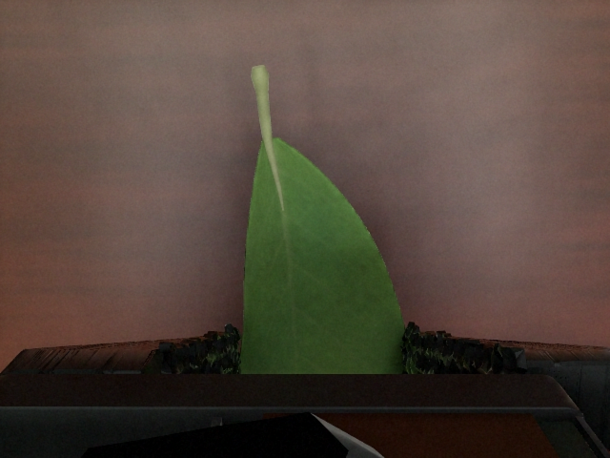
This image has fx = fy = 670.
Query: Report the depth value at the green leaf @ x=339, y=309.
Options: 248 millimetres | 158 millimetres | 389 millimetres
Result: 158 millimetres
Query: Of point x=341, y=351 and point x=244, y=117, which one is farther from the camera?
Options: point x=341, y=351 | point x=244, y=117
Result: point x=244, y=117
Query: What's the depth to point x=609, y=156?
Options: 671 millimetres | 206 millimetres | 453 millimetres | 306 millimetres
Result: 206 millimetres
Query: Could you tell me how far apart the green leaf @ x=339, y=309 and point x=73, y=72 really are?
Options: 111 millimetres | 229 millimetres | 53 millimetres | 475 millimetres
Result: 111 millimetres
Query: Depth estimate for point x=435, y=75, please.
Options: 201 millimetres | 103 millimetres
Result: 201 millimetres
Query: Need depth of point x=24, y=108 from the camera.
Options: 103 millimetres | 204 millimetres | 52 millimetres | 27 millimetres
Result: 204 millimetres
